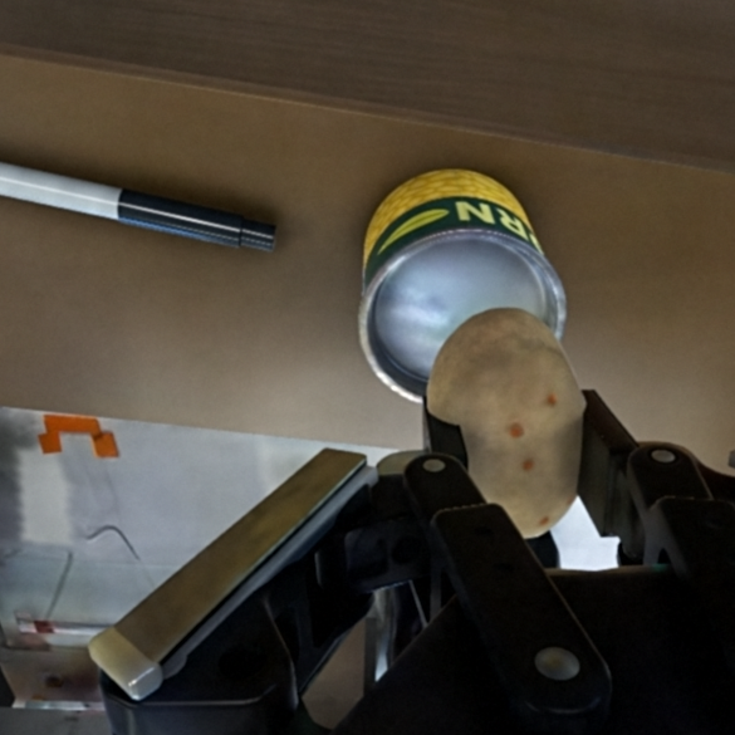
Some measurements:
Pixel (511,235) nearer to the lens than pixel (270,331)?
yes
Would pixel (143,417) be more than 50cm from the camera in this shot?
no
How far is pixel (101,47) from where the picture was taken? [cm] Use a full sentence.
The camera's distance to pixel (101,47) comes out to 34.0cm.
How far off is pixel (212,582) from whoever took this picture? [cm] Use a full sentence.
The camera's distance to pixel (212,582) comes out to 8.9cm.
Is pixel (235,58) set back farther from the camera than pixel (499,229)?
yes
